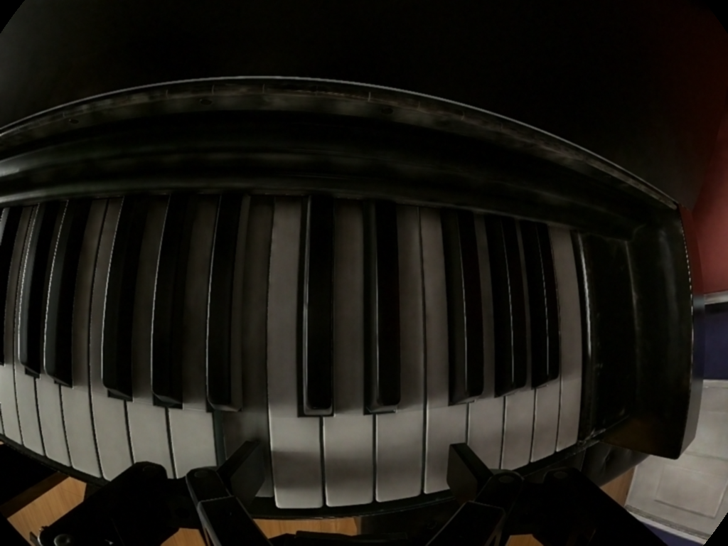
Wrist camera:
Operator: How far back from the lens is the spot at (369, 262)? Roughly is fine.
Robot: Approx. 13 cm
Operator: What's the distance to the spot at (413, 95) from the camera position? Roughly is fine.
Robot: Approx. 9 cm
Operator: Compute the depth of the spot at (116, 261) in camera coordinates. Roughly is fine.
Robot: Approx. 10 cm
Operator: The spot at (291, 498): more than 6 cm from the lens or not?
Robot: Yes
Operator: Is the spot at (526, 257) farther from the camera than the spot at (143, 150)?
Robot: Yes
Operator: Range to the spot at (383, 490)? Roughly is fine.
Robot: Approx. 12 cm
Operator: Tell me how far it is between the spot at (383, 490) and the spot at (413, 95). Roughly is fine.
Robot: Approx. 16 cm
